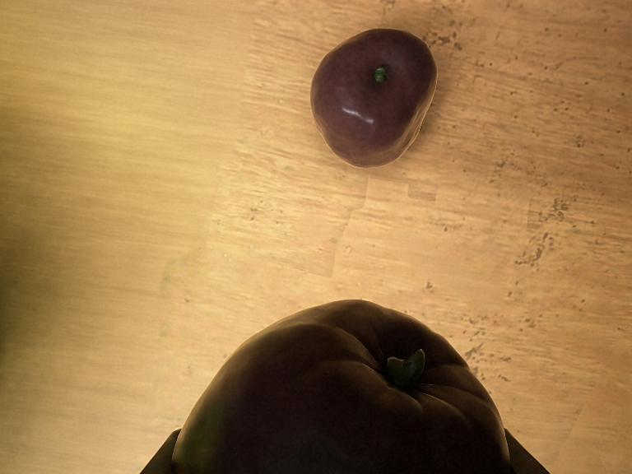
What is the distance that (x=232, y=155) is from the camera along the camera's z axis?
0.25 metres

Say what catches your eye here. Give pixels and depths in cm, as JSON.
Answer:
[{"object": "dark purple fruit", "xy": [371, 112], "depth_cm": 19.2}]

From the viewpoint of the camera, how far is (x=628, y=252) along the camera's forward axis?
24.7 cm

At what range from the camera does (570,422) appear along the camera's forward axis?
243 millimetres

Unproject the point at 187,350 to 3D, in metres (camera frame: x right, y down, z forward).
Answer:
(-0.071, 0.063, 0.247)

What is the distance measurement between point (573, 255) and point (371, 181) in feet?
0.39

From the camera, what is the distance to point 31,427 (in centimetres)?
24.6

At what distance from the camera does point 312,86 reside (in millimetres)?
206

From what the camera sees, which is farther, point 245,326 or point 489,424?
point 245,326

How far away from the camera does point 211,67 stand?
25.3 centimetres

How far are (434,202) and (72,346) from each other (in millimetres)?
216

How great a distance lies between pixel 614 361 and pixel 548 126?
13.4cm

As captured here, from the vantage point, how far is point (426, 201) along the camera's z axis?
9.79 inches

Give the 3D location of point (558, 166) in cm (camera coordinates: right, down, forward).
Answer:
(13.5, -3.9, 24.9)

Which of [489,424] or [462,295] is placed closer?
[489,424]

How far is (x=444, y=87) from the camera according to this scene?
0.25m

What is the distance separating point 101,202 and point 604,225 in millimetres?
280
